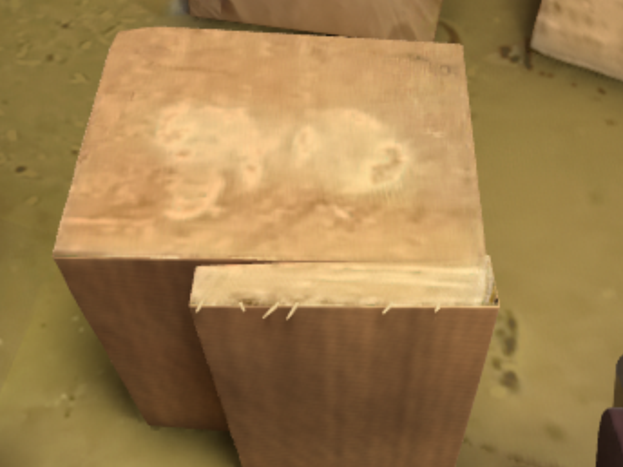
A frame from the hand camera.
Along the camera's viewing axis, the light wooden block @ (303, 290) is 16.0 cm out.
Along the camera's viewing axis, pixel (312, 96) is 19.0 cm out.
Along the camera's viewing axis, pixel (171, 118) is 18.6 cm out.
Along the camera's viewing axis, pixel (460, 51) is 19.9 cm out.
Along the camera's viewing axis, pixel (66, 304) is 25.4 cm out.
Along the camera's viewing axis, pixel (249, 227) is 17.0 cm out.
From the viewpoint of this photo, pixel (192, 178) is 17.7 cm away.
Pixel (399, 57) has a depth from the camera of 19.7 cm.
